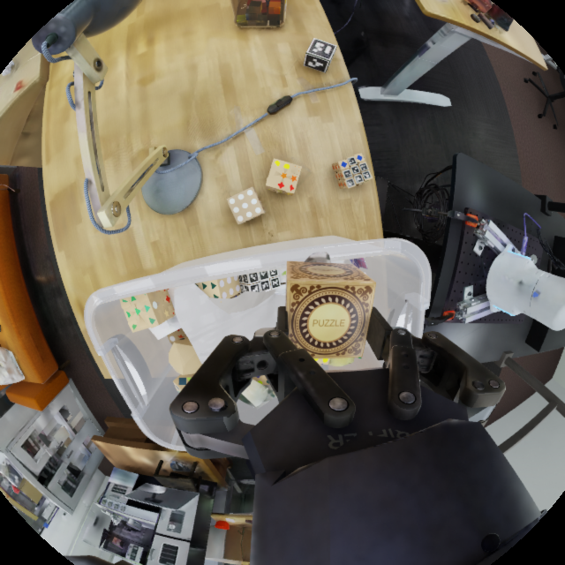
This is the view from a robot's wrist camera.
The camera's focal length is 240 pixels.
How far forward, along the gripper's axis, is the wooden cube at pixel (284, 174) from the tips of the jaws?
30.4 cm
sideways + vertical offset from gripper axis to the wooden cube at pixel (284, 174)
3.0 cm to the left and 13.8 cm up
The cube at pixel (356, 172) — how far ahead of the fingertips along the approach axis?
30.8 cm
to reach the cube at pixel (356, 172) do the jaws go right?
Yes
